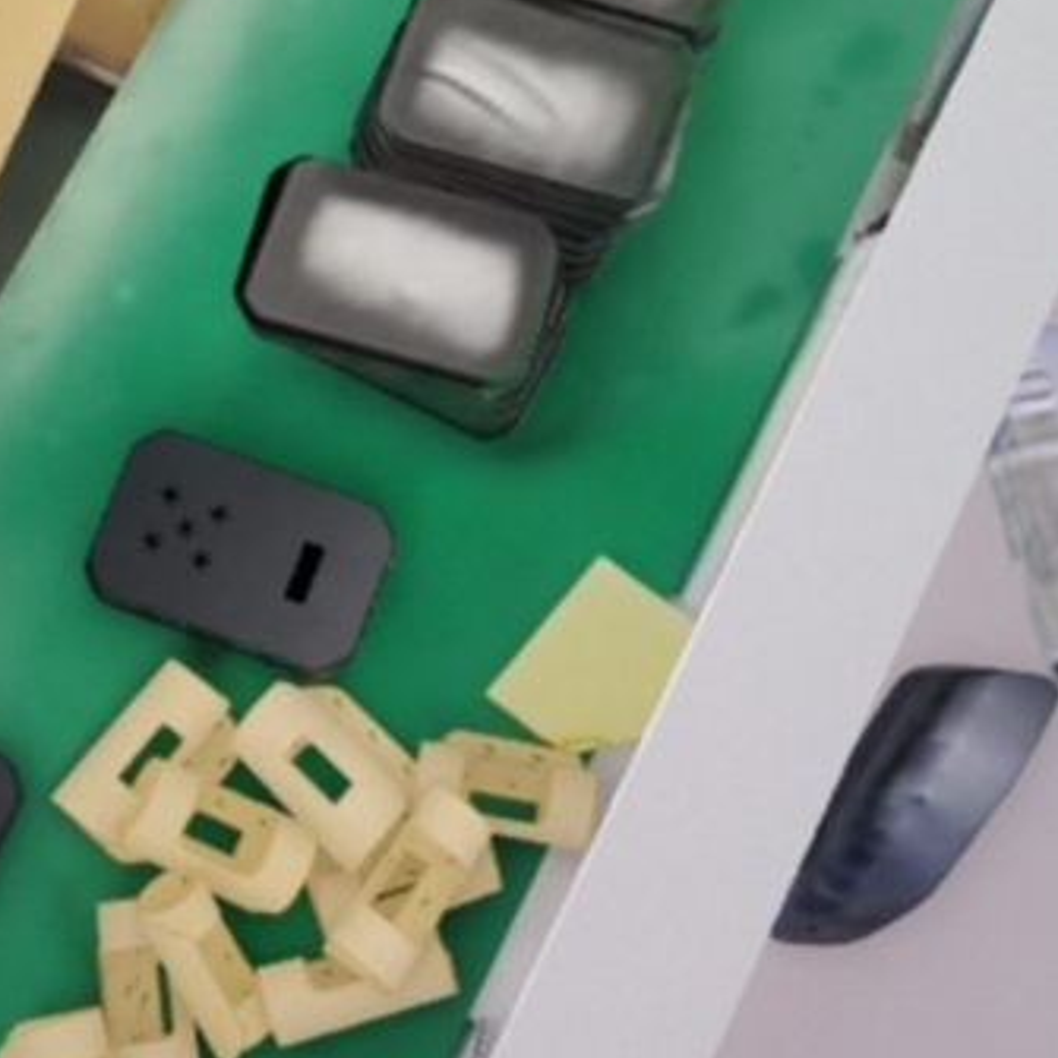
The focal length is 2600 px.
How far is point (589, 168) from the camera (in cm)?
125.7
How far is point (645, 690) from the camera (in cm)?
134.6
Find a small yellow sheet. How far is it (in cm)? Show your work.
Location: (630, 636)
Edges: (541, 741), (660, 597)
Size in the image = √((660 − 541)² + (741 − 597)²) = 187 px
Physical size ≈ 9.7 cm
Distance = focal length × physical size / size in the image = 2600 × 9.7 / 187 = 134.9 cm
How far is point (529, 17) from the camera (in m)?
1.281
